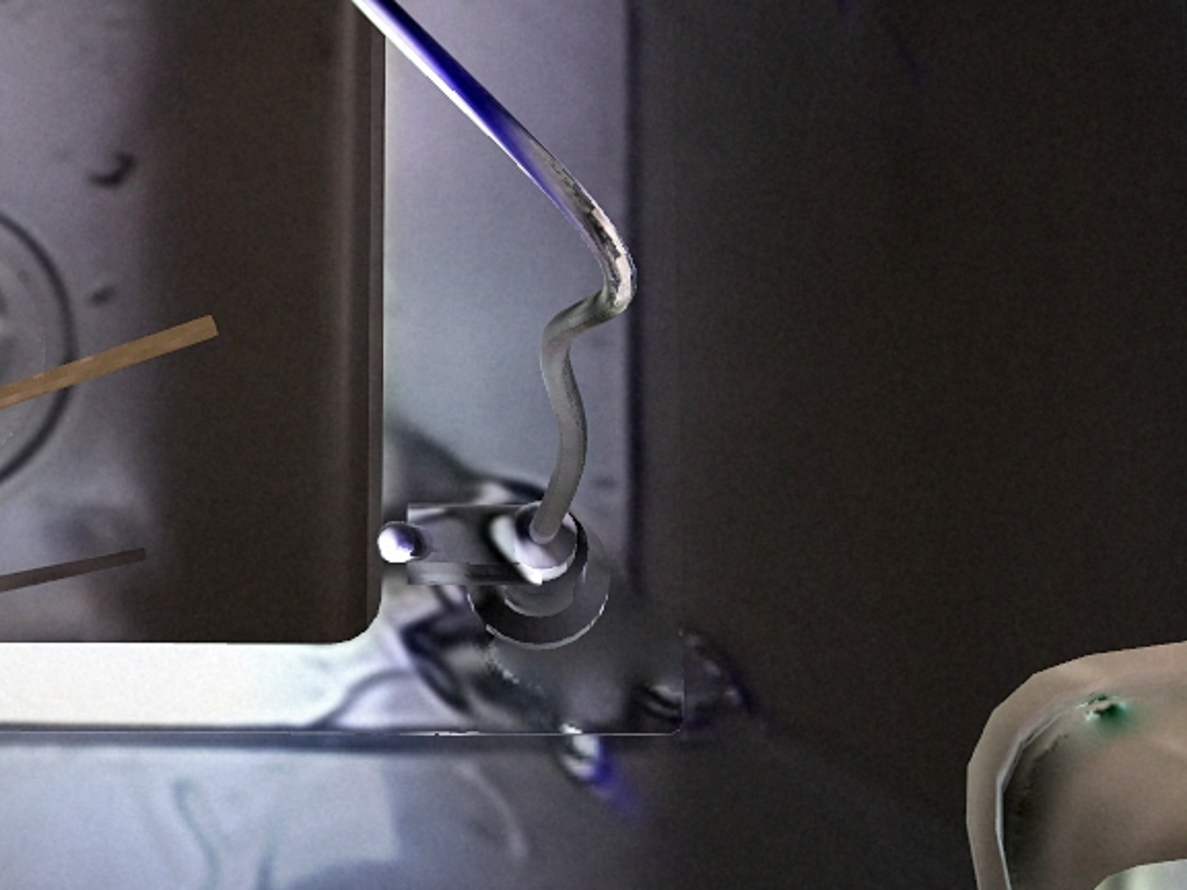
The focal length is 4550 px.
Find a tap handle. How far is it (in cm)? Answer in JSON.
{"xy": [477, 553], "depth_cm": 121.6}
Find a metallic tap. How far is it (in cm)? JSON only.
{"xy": [578, 600], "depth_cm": 124.8}
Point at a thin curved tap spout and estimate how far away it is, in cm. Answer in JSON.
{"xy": [611, 299], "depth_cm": 106.6}
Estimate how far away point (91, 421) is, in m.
1.491
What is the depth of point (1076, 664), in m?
1.100
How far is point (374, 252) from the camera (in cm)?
143.3
